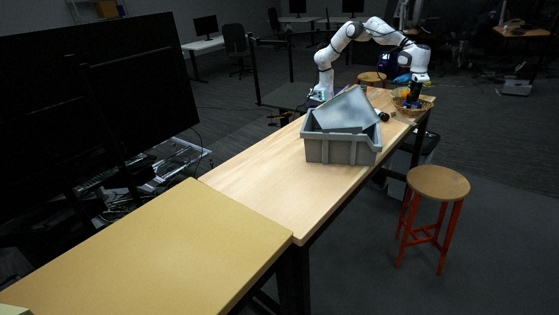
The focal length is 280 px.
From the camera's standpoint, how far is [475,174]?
2685mm

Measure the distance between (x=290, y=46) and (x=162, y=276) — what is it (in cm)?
219.1

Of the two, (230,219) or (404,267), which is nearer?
(230,219)

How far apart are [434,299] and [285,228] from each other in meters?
1.367

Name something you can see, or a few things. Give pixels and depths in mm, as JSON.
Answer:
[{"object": "grey plastic storage bin", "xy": [353, 151], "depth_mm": 1203}, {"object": "stool", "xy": [419, 176], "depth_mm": 1669}, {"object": "brown basket", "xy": [400, 108], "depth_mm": 1622}, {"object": "grey flat slab", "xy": [356, 105], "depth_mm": 1340}]

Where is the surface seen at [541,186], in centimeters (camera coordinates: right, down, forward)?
(233.7, 26.1, 247.8)

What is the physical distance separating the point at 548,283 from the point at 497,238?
0.373 meters

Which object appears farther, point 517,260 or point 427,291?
point 517,260

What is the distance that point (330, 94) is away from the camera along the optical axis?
2206mm

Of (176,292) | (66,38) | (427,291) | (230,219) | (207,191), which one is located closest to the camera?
(176,292)

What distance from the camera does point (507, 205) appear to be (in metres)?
2.326

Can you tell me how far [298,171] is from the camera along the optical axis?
1.258 m

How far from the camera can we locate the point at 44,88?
53.93 inches

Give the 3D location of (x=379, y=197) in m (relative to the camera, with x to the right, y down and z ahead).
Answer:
(0.916, 0.367, 2.537)

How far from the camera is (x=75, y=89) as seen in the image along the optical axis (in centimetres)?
147.8

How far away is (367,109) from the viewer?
4.390ft

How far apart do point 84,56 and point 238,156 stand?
3.239ft

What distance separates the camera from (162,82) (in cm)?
184.9
